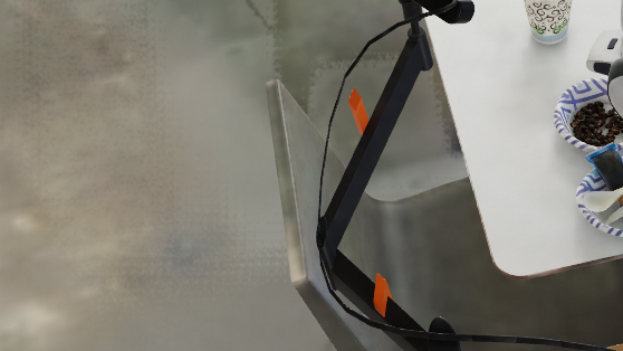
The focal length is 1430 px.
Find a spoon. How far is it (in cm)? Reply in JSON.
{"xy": [602, 201], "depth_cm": 212.4}
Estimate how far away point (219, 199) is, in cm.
323.6
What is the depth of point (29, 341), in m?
3.078
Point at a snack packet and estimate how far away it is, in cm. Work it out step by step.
Position in the image: (615, 168)
Opposite edges: (599, 148), (619, 187)
Span in pixels = √((619 - 599)² + (187 - 148)²) = 44 px
Real span ≈ 6.9 cm
Depth = focal length × real span / span in pixels = 1430 × 6.9 / 44 = 224.2 cm
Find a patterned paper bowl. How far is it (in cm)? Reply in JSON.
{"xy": [573, 98], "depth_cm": 225.2}
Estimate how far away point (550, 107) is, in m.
2.281
